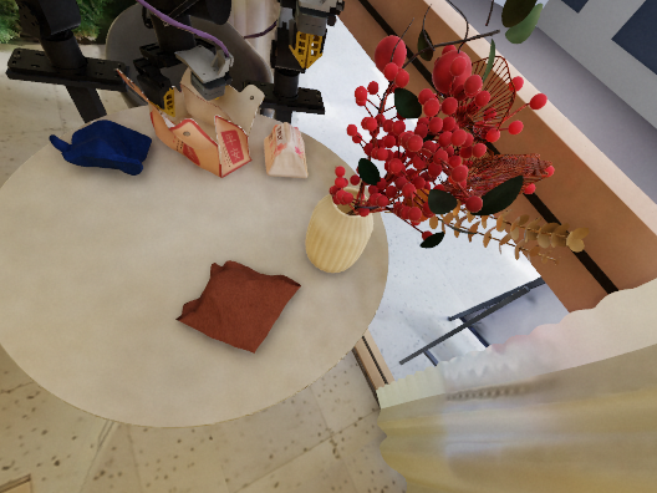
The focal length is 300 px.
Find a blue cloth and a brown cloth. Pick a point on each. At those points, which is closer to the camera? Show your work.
Blue cloth: pixel (111, 153), depth: about 52.0 cm
Brown cloth: pixel (230, 319), depth: about 45.7 cm
Compare the depths: 45.7 < 52.0
Answer: brown cloth
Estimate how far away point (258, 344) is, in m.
0.461
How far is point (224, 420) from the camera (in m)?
0.424
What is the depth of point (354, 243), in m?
0.488
